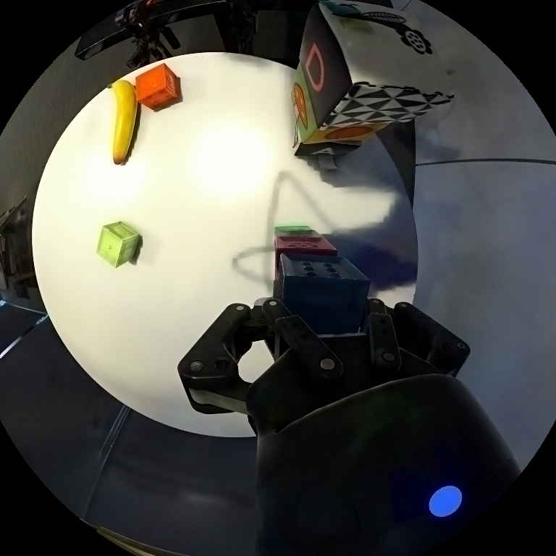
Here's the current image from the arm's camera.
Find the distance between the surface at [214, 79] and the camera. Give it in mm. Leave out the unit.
232
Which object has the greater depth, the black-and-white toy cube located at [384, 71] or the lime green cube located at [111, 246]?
lime green cube
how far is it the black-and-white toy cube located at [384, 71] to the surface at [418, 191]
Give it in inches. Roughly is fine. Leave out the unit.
47
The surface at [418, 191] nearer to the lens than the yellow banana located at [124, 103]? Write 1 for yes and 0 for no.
0
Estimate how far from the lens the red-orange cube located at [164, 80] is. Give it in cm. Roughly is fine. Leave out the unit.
19
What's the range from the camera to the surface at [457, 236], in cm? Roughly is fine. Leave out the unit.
69
